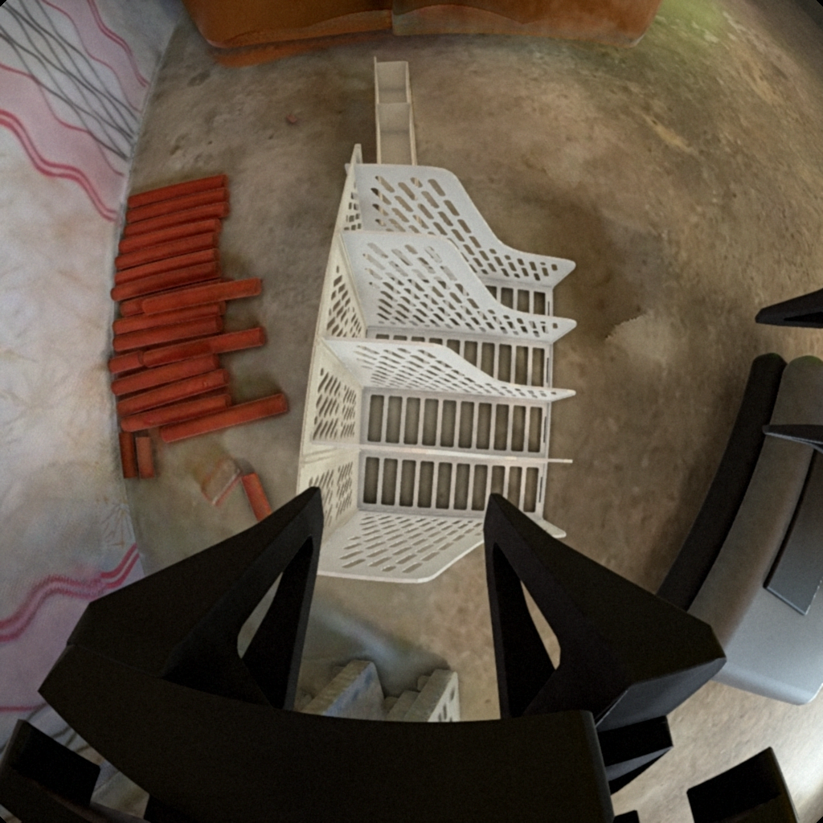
Give the fingertip-relative position of the white plastic rack seen at [472, 283], gripper frame.
A) right 5.7 centimeters; up 2.0 centimeters; forward 28.4 centimeters B) left 5.7 centimeters; down 2.0 centimeters; forward 28.4 centimeters C) right 5.7 centimeters; down 2.0 centimeters; forward 28.4 centimeters D) left 5.7 centimeters; up 2.0 centimeters; forward 28.4 centimeters
=> A
Give the fingertip-relative position of the spot at pixel [358, 168], gripper frame.
A) right 4.3 centimeters; up 12.4 centimeters; forward 25.0 centimeters B) left 4.3 centimeters; down 12.4 centimeters; forward 25.0 centimeters C) left 4.3 centimeters; up 12.4 centimeters; forward 25.0 centimeters D) right 4.3 centimeters; down 12.4 centimeters; forward 25.0 centimeters
=> C
how much to nudge the hand left or right for the spot at pixel [526, 464]
A) left 15.3 centimeters B) right 15.3 centimeters
=> B
Before grasping the spot at pixel [372, 446], should you move the gripper right?
A) No B) Yes
=> A
